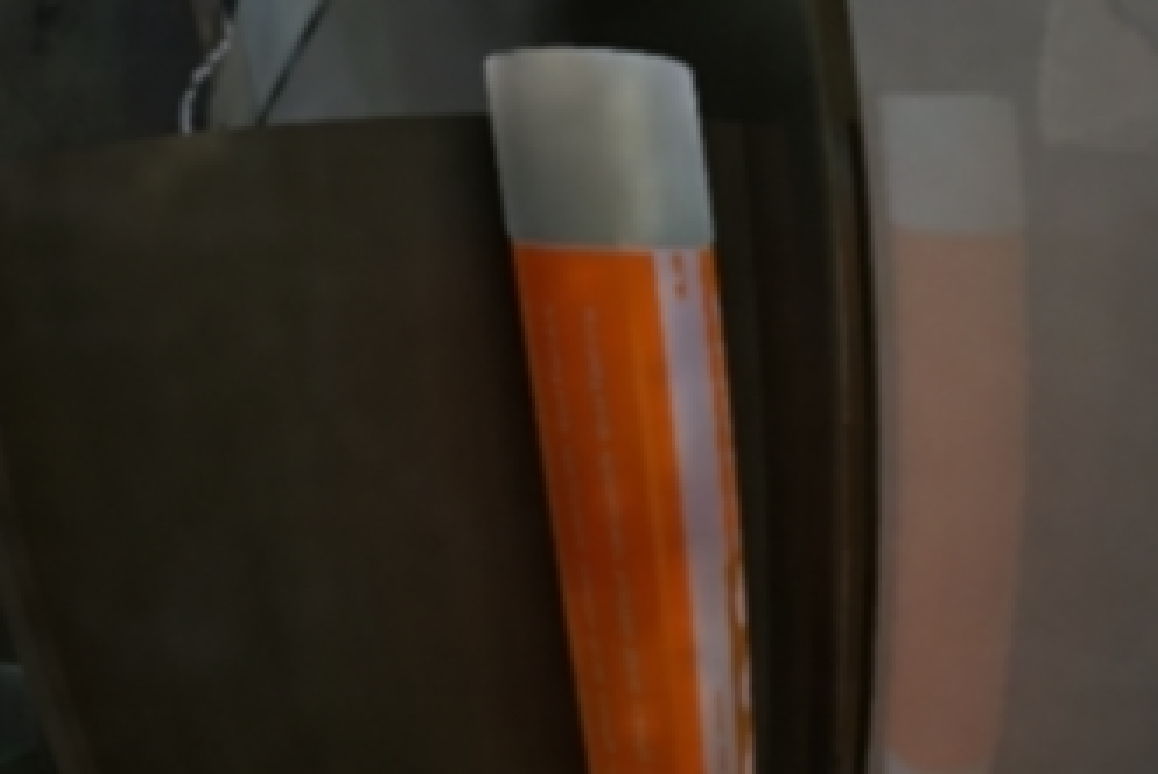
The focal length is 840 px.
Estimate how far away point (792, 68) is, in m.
0.078
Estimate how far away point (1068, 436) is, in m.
0.060
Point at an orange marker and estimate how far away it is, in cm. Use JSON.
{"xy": [613, 260], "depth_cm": 6.4}
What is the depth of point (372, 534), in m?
0.074
